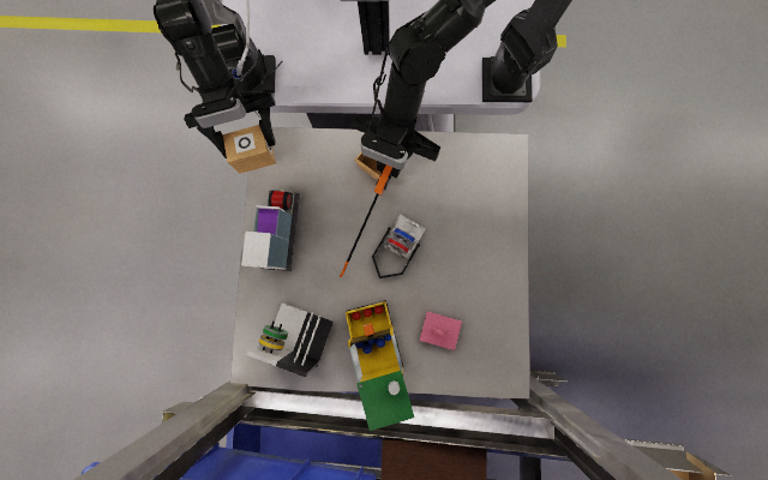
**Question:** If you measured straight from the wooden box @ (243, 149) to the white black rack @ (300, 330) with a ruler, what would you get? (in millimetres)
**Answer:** 369

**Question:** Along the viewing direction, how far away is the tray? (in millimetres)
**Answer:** 771

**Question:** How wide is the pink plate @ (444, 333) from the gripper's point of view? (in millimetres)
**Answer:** 71

